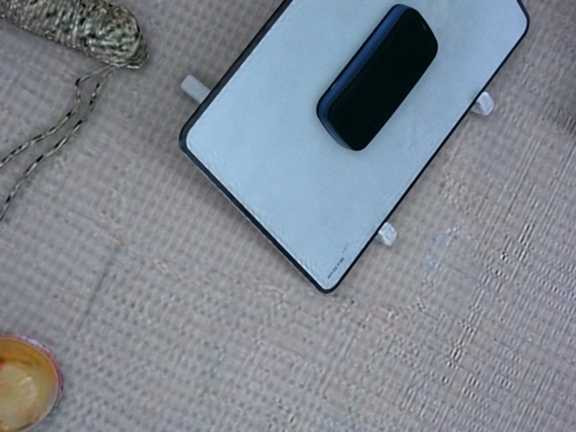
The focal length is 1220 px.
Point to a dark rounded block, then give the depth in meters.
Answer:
(381, 62), 0.908 meters

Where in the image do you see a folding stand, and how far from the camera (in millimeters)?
[202,92], 1006 millimeters

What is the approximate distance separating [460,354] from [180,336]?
240 mm

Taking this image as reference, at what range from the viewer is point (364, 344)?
102.5 cm

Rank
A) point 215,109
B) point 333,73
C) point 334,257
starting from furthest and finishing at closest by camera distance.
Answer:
point 334,257 > point 333,73 > point 215,109

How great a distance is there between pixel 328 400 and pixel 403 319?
0.093 m

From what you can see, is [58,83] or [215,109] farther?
[58,83]

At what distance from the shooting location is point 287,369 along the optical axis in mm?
1012

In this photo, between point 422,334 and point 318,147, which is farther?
point 422,334

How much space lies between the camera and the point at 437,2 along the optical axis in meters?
0.954

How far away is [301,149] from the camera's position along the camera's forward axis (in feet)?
2.993

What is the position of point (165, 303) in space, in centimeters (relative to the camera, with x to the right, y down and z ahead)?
(-10.1, 7.2, 99.9)

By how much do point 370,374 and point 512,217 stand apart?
0.185 m

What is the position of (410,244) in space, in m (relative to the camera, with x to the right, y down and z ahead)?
(0.104, 0.024, 1.038)

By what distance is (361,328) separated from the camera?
1.026 m

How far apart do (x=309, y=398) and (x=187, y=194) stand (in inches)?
7.77

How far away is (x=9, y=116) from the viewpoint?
98.8 centimetres

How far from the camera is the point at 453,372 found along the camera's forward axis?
1.037 metres

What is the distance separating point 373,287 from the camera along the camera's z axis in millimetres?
1030
